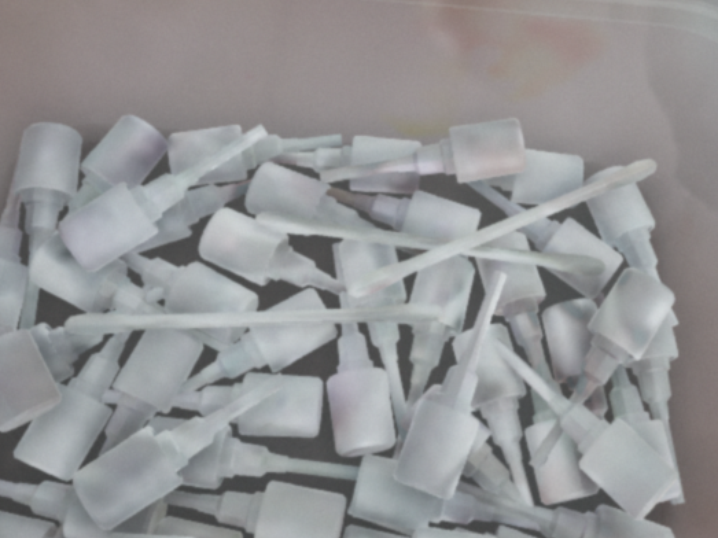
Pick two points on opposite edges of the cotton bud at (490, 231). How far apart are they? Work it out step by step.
Actual size: about 7.2 cm
Endpoints: (348, 291), (656, 162)
Apparent size = sqrt((656 - 348)^2 + (291 - 162)^2) = 334 px
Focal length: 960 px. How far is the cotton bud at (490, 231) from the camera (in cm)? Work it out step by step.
Depth = focal length * actual size / apparent size = 960 * 7.2 / 334 = 20.7 cm
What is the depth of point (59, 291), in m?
0.193
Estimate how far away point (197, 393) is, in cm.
18.9
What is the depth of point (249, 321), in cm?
18.8
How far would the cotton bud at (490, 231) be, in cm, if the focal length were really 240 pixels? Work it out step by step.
Depth = focal length * actual size / apparent size = 240 * 7.2 / 334 = 5.2 cm
